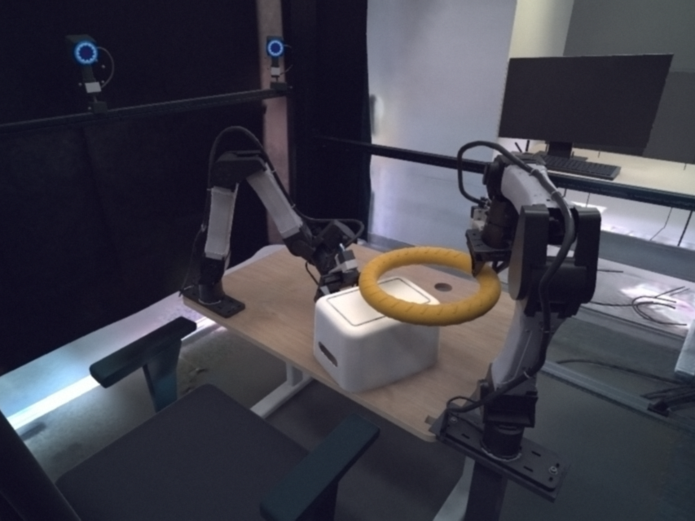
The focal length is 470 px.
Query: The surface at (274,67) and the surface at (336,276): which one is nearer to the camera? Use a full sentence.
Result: Looking at the surface at (274,67) and the surface at (336,276), the camera sits closer to the surface at (336,276).
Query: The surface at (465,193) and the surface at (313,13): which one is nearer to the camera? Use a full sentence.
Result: Looking at the surface at (465,193) and the surface at (313,13), the camera sits closer to the surface at (465,193).
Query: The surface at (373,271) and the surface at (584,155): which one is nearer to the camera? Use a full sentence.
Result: Looking at the surface at (373,271) and the surface at (584,155), the camera sits closer to the surface at (373,271).
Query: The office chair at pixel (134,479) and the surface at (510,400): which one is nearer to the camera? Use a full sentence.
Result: Looking at the office chair at pixel (134,479) and the surface at (510,400), the camera sits closer to the surface at (510,400).
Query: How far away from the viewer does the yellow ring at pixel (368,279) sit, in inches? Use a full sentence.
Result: The yellow ring at pixel (368,279) is at a depth of 37.8 inches.
